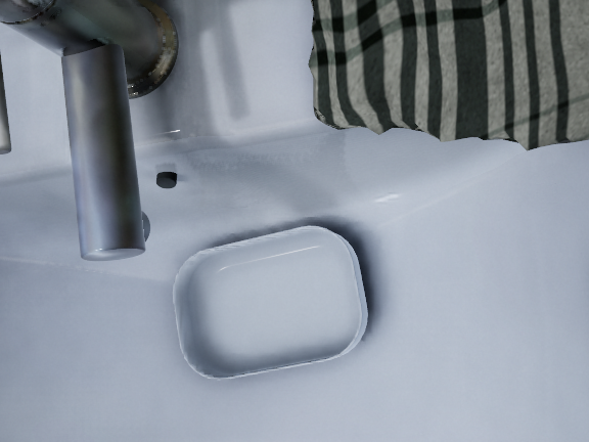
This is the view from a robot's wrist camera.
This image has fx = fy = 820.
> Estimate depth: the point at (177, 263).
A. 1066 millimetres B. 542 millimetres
B
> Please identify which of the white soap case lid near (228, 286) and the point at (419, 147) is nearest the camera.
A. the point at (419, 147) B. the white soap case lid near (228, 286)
A
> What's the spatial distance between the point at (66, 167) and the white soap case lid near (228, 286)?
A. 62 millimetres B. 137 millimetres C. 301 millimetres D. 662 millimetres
B
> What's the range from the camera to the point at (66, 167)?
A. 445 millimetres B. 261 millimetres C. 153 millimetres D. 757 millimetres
A
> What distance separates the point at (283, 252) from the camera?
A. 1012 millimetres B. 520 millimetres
B
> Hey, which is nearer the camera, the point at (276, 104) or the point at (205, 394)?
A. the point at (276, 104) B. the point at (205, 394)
A
